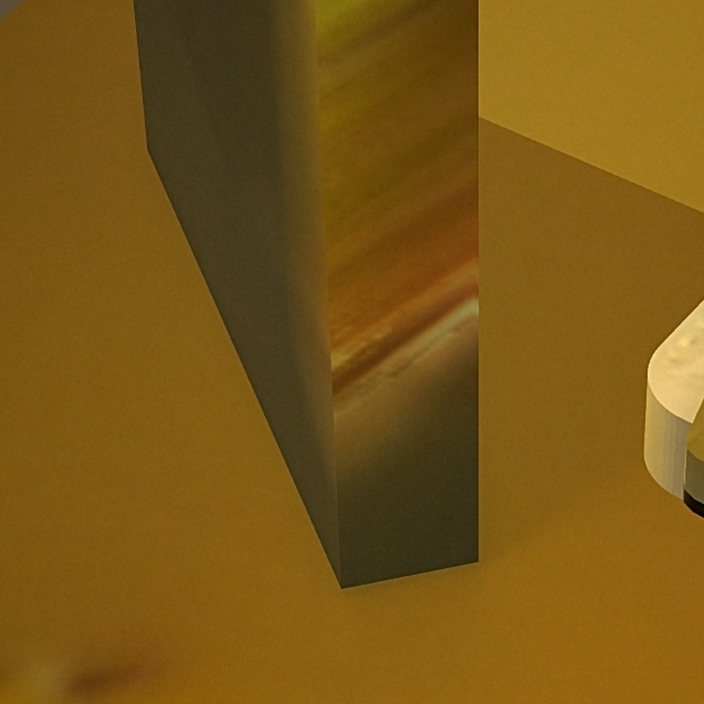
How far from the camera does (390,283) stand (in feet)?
1.984

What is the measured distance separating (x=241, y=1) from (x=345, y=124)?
50mm

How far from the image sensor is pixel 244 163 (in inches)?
25.56

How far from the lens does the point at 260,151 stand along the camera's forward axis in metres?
0.631

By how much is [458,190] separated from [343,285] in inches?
1.10

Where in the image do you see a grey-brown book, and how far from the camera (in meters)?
(277, 32), 0.589 meters

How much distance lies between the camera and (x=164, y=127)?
73.0 centimetres

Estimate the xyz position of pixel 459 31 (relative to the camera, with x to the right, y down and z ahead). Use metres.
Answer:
(0.018, -0.055, 0.568)

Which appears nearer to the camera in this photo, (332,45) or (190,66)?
(332,45)

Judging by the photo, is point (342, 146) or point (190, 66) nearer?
point (342, 146)

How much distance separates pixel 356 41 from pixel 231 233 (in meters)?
0.125

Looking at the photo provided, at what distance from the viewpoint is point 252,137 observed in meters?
0.635

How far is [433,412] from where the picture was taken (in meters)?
0.631

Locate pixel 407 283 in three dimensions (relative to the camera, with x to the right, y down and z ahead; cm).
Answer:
(1.0, -1.3, 60.6)

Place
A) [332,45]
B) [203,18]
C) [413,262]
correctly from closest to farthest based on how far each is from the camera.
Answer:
[332,45] → [413,262] → [203,18]

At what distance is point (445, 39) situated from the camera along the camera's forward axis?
568mm

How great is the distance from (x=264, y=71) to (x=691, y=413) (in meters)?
0.125

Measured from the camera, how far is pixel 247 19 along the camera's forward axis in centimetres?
61.3
